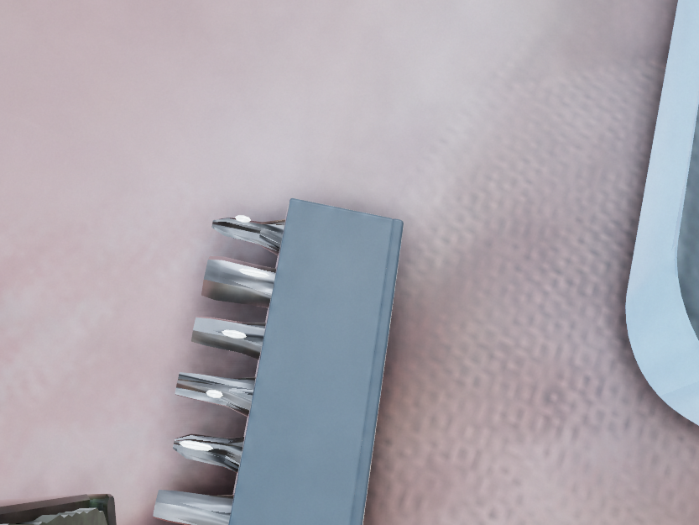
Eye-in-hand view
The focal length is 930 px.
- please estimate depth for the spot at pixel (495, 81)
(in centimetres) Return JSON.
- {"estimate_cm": 15.7}
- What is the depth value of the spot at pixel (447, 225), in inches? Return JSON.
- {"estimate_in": 5.8}
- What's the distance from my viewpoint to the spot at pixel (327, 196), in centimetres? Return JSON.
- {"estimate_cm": 14.5}
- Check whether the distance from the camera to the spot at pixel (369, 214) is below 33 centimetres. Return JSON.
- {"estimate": true}
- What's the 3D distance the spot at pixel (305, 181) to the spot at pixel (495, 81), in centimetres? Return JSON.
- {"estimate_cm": 3.8}
